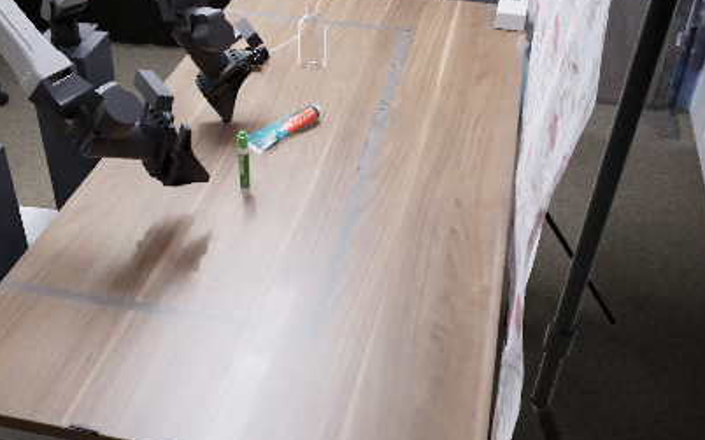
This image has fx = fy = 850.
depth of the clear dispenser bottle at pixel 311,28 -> about 1.75m
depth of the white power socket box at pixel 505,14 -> about 1.99m
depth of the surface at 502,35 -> about 1.99m
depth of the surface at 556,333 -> about 0.83m
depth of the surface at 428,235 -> about 1.38m
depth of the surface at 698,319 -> about 2.49m
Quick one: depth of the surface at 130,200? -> about 1.43m
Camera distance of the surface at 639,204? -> about 2.94m
